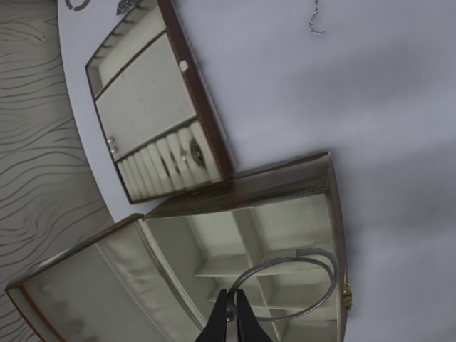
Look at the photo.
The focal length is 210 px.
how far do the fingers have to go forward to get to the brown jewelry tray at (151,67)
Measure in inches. Roughly 5 in.
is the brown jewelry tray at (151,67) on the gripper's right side nope
